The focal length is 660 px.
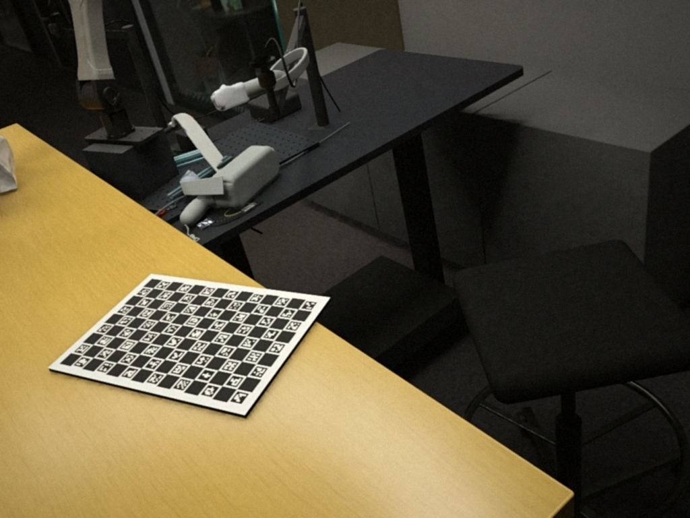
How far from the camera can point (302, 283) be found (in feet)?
9.045

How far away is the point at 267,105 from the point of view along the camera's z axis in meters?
1.856

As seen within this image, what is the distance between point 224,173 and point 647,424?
1337 millimetres

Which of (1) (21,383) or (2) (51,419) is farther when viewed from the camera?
(1) (21,383)

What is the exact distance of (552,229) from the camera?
81.76 inches

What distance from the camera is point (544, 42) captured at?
2.276 meters

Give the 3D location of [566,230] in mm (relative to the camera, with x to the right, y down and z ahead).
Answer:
(679, -88, 2034)

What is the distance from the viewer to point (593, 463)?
5.808 feet

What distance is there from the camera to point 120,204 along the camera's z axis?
1.268 metres

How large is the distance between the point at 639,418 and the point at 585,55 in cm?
116.1

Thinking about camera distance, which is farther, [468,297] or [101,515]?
[468,297]

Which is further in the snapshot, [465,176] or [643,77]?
[465,176]

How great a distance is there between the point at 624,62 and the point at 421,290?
96.2 cm

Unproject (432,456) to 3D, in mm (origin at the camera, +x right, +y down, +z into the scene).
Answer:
(83, 189, 634)

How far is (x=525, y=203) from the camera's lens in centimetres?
211.4

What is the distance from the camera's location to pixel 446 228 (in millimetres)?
2501

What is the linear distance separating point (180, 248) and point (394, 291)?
1.230 meters
